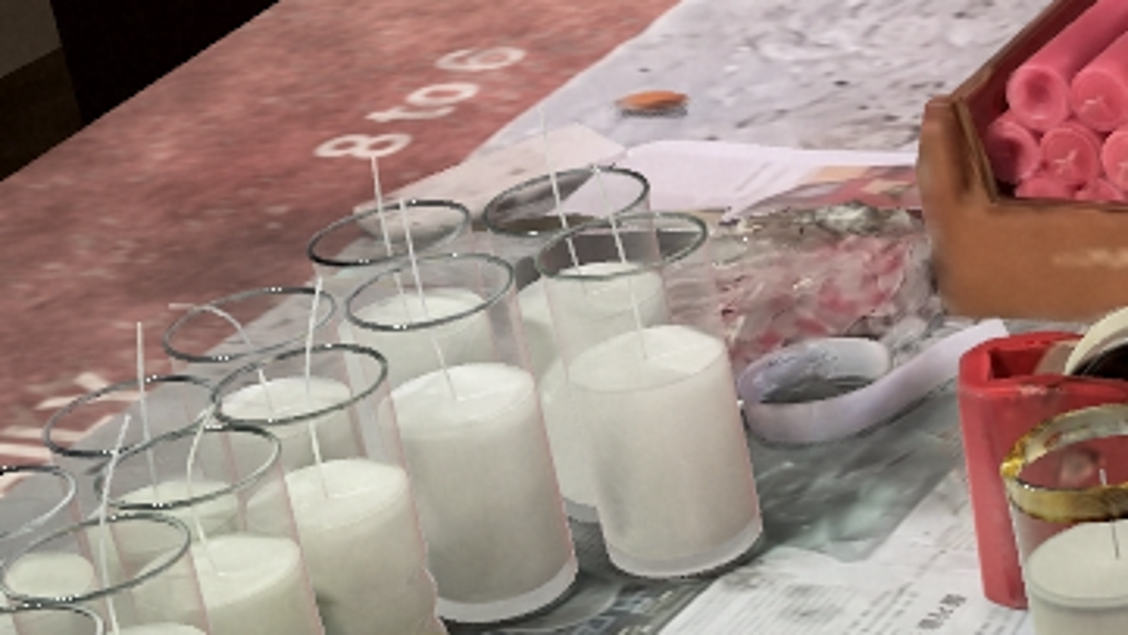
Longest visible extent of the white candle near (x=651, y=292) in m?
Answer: 0.17
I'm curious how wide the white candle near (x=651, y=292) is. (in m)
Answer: 0.07
